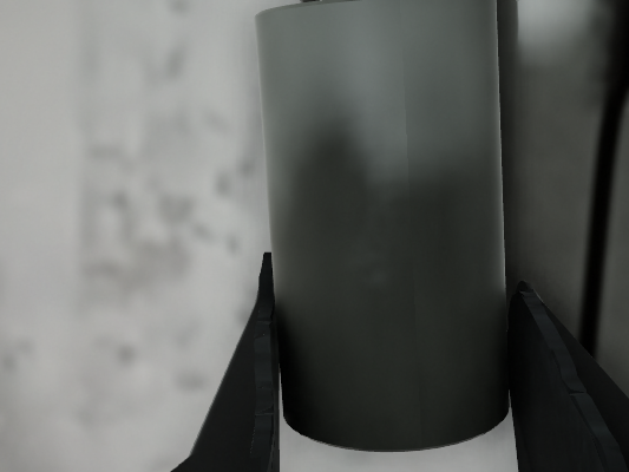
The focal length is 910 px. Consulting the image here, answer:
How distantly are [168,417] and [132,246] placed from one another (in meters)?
0.021

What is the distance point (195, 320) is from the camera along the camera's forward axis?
10.4 centimetres

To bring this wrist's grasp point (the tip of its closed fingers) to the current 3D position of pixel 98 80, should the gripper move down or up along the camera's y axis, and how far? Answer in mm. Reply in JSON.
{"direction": "up", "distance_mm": 22}

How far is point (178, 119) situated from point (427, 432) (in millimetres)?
45

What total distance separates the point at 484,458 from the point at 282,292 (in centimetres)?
3.7

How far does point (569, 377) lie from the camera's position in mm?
70

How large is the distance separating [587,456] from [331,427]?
0.076 ft

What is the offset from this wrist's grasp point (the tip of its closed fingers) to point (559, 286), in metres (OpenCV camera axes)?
(0.019, 0.001, 0.005)

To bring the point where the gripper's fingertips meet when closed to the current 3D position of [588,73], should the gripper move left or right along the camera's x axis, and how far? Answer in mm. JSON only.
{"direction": "right", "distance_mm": 21}

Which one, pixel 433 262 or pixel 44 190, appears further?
pixel 44 190

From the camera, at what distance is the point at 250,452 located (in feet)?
0.209

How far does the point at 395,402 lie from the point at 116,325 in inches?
1.63

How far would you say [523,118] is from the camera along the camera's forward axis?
0.315ft

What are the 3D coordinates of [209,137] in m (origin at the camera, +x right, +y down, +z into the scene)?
(-0.012, -0.011, 0.100)

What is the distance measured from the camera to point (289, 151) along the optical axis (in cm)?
7.7

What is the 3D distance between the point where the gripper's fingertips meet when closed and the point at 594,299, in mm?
23

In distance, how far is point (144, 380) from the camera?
0.348 ft

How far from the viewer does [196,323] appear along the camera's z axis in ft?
0.342

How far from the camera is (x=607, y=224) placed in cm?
9.7

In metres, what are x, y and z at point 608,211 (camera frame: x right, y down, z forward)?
(0.031, -0.003, 0.097)

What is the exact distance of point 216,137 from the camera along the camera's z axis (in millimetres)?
100

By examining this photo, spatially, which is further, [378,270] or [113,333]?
[113,333]

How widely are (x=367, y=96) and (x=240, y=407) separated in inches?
1.04

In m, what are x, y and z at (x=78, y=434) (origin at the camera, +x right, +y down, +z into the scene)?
(-0.028, 0.024, 0.108)
